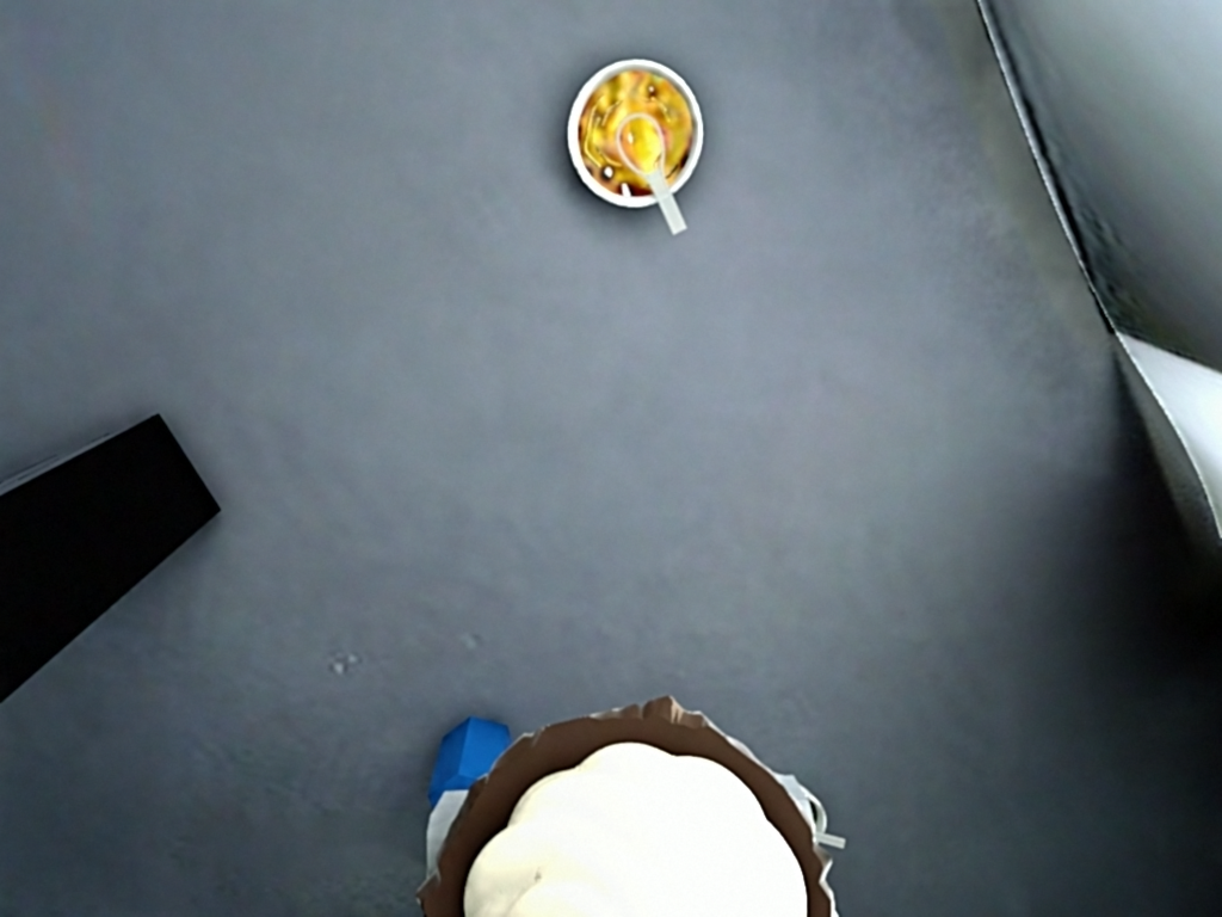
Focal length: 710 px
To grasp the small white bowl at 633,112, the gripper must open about 3.9cm.
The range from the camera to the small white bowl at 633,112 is 21.2cm.
